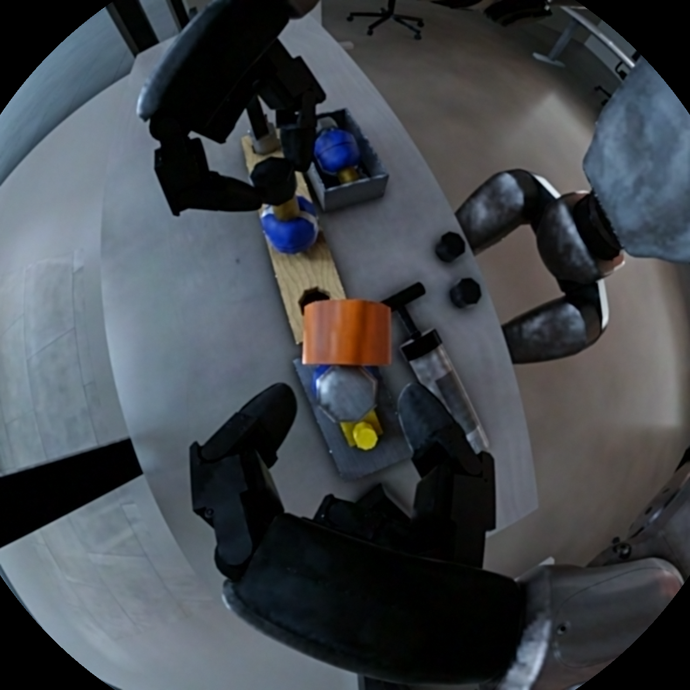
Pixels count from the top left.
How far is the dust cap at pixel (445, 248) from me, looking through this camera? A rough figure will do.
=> Roughly 11 inches.
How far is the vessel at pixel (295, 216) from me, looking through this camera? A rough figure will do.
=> Roughly 8 inches.
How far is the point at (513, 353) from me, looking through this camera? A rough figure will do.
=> Roughly 18 inches.
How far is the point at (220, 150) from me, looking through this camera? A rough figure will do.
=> Roughly 12 inches.
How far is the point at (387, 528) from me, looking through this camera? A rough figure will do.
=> Roughly 4 inches.
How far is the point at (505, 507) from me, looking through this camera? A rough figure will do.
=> Roughly 11 inches.
